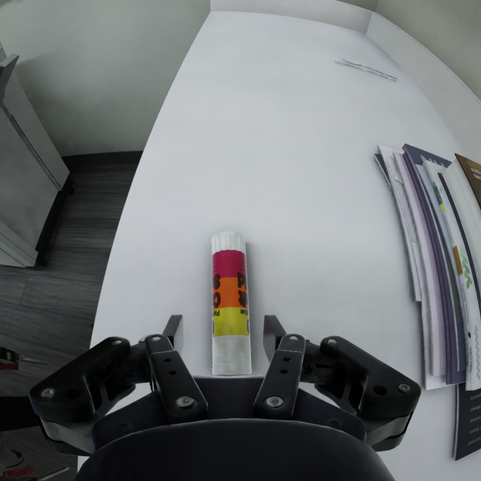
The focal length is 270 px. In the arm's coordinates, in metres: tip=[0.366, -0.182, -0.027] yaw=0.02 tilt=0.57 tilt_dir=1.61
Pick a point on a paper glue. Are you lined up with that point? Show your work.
Paper glue: at (233, 313)
Spot straight below the gripper: (222, 332)
Error right in the picture ≈ 0.007 m
Error up in the picture ≈ 0.014 m
Picture right, in the arm's axes = (cos(yaw), sin(yaw)) = (cos(0.02), sin(0.02)) = (1.000, 0.020)
Picture up, in the arm's axes = (-sin(yaw), cos(yaw)) = (-0.020, 1.000)
Move = error right × picture right + error up × picture up = 0.007 × (1.000, 0.020) + 0.014 × (-0.020, 1.000) = (0.007, 0.014) m
New position = tip + move = (0.366, -0.182) + (0.007, 0.014) = (0.373, -0.168) m
Distance to move = √(0.007² + 0.014²) = 0.016 m
Lined up (within 0.02 m)? 0.016 < 0.02, so yes
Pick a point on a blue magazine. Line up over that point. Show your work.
Blue magazine: at (421, 156)
Spot straight below the gripper: (222, 332)
Error right in the picture ≈ 0.262 m
Error up in the picture ≈ 0.199 m
Picture right, in the arm's axes = (cos(yaw), sin(yaw)) = (cos(0.02), sin(0.02)) = (1.000, 0.020)
Picture up, in the arm's axes = (-sin(yaw), cos(yaw)) = (-0.020, 1.000)
Move = error right × picture right + error up × picture up = 0.262 × (1.000, 0.020) + 0.199 × (-0.020, 1.000) = (0.258, 0.204) m
New position = tip + move = (0.366, -0.182) + (0.258, 0.204) = (0.624, 0.022) m
Distance to move = √(0.258² + 0.204²) = 0.329 m
Lined up already (within 0.02 m)? 0.329 ≥ 0.02, so no
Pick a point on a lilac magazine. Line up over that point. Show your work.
Lilac magazine: at (434, 311)
Spot straight below the gripper: (222, 332)
Error right in the picture ≈ 0.204 m
Error up in the picture ≈ 0.005 m
Picture right, in the arm's axes = (cos(yaw), sin(yaw)) = (cos(0.02), sin(0.02)) = (1.000, 0.020)
Picture up, in the arm's axes = (-sin(yaw), cos(yaw)) = (-0.020, 1.000)
Move = error right × picture right + error up × picture up = 0.204 × (1.000, 0.020) + 0.005 × (-0.020, 1.000) = (0.204, 0.009) m
New position = tip + move = (0.366, -0.182) + (0.204, 0.009) = (0.570, -0.173) m
Distance to move = √(0.204² + 0.009²) = 0.204 m
Lined up already (within 0.02 m)? 0.204 ≥ 0.02, so no
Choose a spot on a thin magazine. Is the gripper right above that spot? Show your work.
Thin magazine: at (440, 223)
Spot straight below the gripper: (222, 332)
Error right in the picture ≈ 0.237 m
Error up in the picture ≈ 0.094 m
Picture right, in the arm's axes = (cos(yaw), sin(yaw)) = (cos(0.02), sin(0.02)) = (1.000, 0.020)
Picture up, in the arm's axes = (-sin(yaw), cos(yaw)) = (-0.020, 1.000)
Move = error right × picture right + error up × picture up = 0.237 × (1.000, 0.020) + 0.094 × (-0.020, 1.000) = (0.235, 0.099) m
New position = tip + move = (0.366, -0.182) + (0.235, 0.099) = (0.601, -0.083) m
Distance to move = √(0.235² + 0.099²) = 0.255 m
Lined up (within 0.02 m)? 0.255 ≥ 0.02, so no
